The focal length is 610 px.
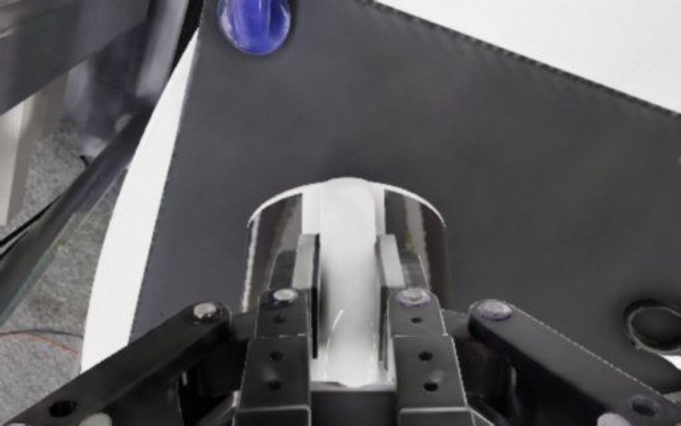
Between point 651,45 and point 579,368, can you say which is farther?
point 651,45

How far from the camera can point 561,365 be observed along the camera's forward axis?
12.1 centimetres

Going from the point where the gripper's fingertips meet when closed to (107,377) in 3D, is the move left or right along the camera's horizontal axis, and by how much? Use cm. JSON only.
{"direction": "left", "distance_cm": 4.8}

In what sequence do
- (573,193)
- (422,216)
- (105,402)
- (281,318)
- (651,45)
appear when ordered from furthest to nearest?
(573,193) → (651,45) → (422,216) → (281,318) → (105,402)

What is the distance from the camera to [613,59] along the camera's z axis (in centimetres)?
27.0

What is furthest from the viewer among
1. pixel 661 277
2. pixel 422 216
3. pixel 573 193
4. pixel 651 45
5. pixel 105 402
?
pixel 661 277

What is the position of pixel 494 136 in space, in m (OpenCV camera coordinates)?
(0.072, -0.036, 0.286)

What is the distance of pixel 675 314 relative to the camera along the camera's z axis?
33.4cm

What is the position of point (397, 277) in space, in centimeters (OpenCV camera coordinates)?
(1.5, 1.7, 15.8)

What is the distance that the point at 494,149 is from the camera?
28.9 centimetres

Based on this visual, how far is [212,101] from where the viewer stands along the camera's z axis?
27.9 cm

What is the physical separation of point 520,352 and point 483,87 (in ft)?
0.569

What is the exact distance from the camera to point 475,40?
265 millimetres

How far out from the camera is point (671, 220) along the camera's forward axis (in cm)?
30.6

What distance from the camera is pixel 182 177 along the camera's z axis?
0.298 metres

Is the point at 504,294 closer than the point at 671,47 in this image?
No

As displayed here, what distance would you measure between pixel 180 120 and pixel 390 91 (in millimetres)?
99

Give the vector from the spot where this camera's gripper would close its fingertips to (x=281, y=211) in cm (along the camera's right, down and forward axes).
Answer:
(-2.5, -1.6, 4.5)

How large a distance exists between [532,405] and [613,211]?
206mm

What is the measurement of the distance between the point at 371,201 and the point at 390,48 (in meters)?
0.104

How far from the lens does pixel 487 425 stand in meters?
0.107

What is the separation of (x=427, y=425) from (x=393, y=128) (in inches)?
8.01

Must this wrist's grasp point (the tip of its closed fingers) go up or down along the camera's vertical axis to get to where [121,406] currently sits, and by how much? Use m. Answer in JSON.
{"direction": "down", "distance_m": 0.021}

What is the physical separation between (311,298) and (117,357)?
0.049 metres

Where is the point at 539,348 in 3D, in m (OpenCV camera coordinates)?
(0.042, 0.028, 0.127)

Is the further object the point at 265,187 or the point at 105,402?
the point at 265,187

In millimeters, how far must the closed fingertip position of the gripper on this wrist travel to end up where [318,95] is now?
111
